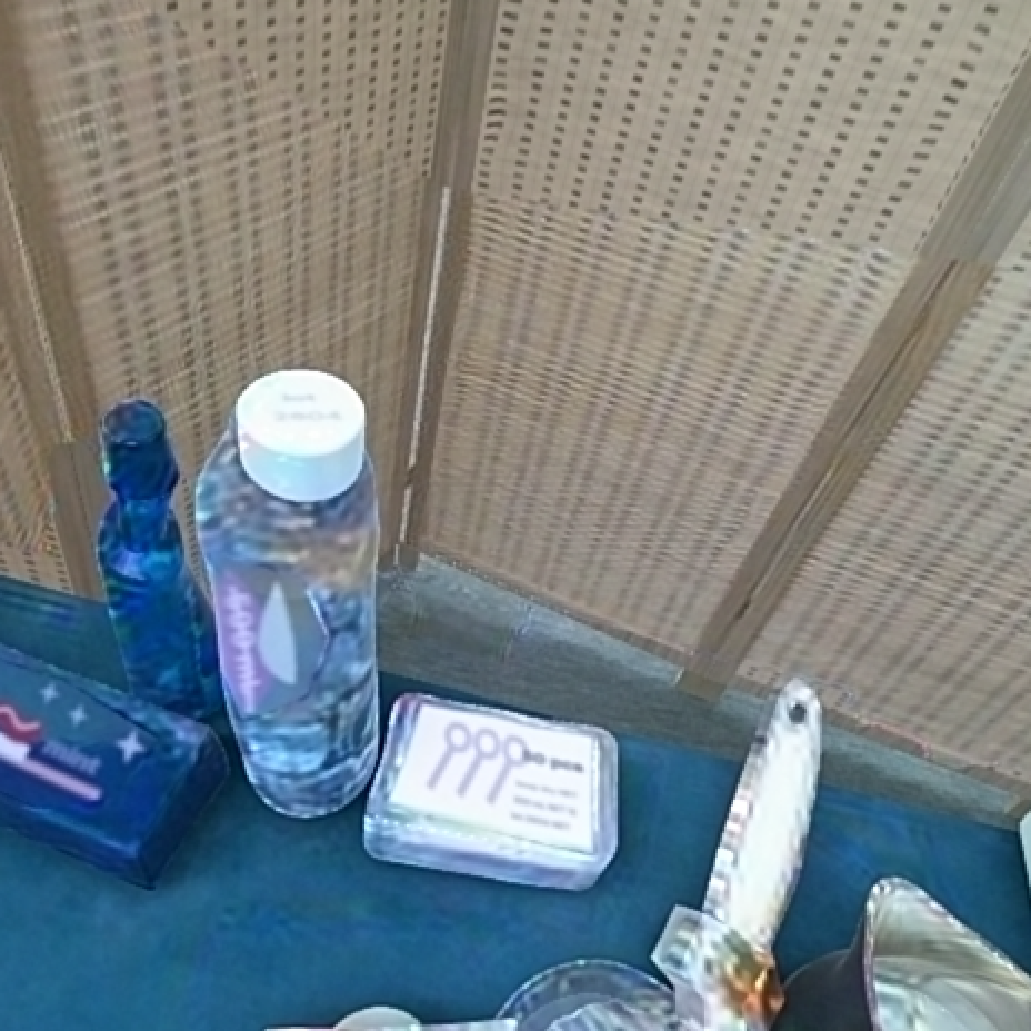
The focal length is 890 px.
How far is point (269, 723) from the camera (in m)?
0.30
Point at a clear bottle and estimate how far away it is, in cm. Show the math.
Position in the image: (314, 661)
Endpoints: (216, 611), (375, 611)
Size in pixels = 375 − 216 = 159 px
Physical size ≈ 4.9 cm
Depth = focal length × physical size ÷ size in pixels = 890 × 4.9 ÷ 159 = 27.4 cm
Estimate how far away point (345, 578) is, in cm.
25.8
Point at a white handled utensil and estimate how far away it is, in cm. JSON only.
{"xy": [707, 981], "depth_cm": 29.5}
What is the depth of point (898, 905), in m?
0.29
